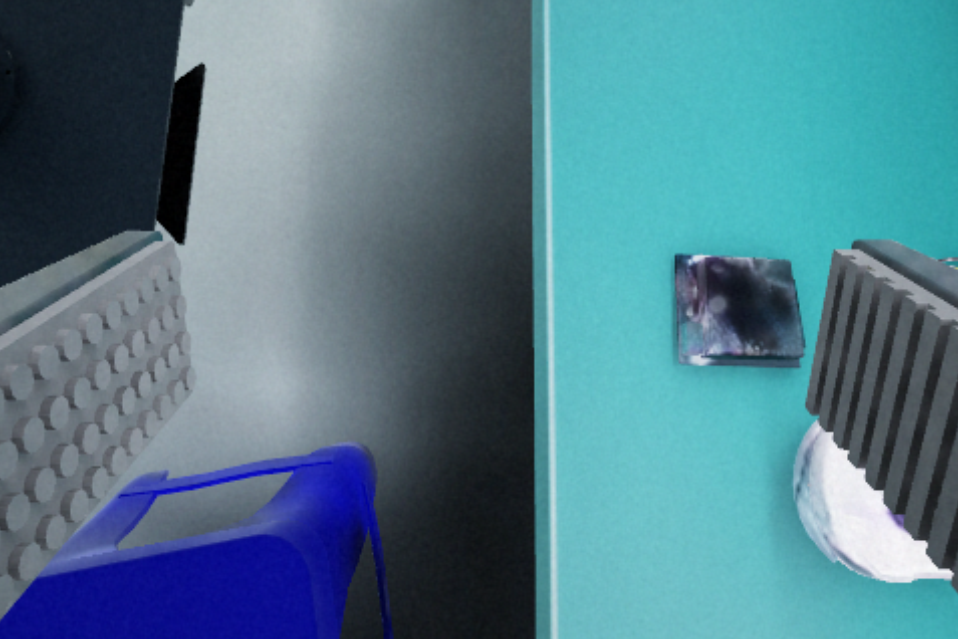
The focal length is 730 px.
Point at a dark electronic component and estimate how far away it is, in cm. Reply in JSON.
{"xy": [764, 312], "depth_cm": 32.1}
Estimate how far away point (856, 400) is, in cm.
8.4
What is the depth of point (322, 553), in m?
0.608
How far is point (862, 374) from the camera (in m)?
0.083
